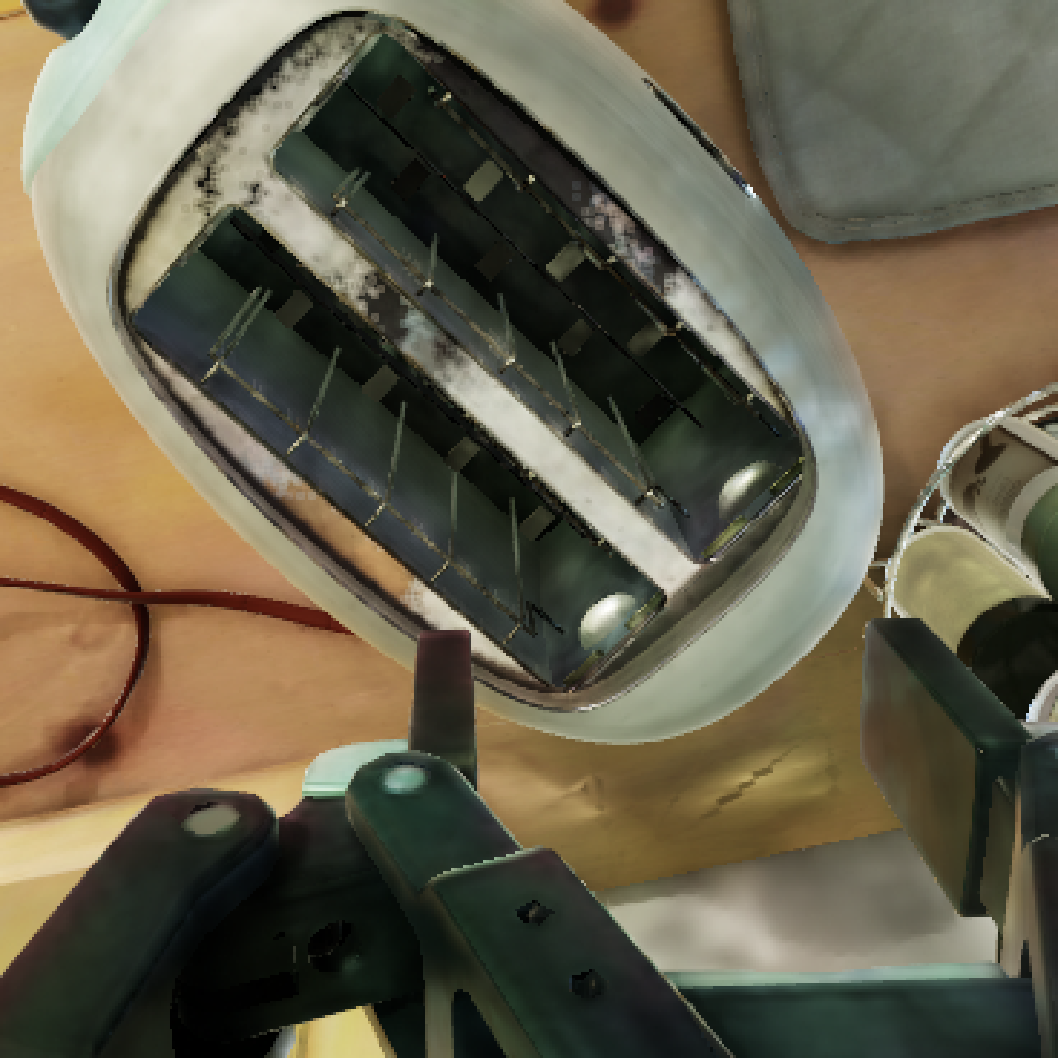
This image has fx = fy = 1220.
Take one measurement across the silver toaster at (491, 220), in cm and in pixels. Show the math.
True size ≈ 14.4 cm
Edges: (210, 502), (643, 69)
Apparent size = √((643 − 210)² + (502 − 69)²) = 612 px
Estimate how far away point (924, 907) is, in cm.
52.4
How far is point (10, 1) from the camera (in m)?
0.42
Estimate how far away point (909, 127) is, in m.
0.43
